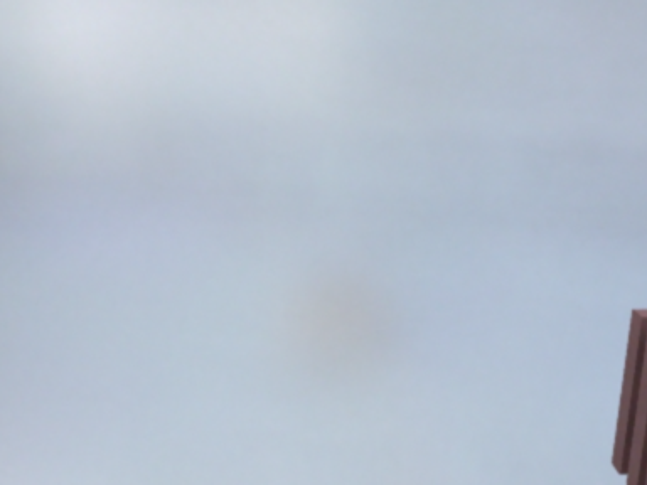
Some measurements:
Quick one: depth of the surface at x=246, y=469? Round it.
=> Approx. 27 cm
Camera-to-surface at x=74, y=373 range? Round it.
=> Approx. 29 cm
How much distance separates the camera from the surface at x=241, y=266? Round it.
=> Approx. 32 cm
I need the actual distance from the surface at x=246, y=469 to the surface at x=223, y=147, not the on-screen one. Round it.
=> Approx. 15 cm
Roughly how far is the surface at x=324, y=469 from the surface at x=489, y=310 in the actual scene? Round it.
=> Approx. 10 cm
